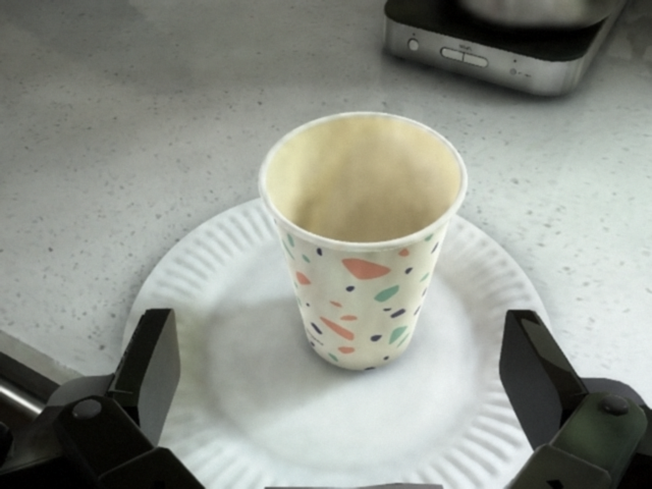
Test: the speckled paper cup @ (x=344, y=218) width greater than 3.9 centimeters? yes
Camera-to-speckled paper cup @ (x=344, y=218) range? About 33.5 centimeters from the camera.
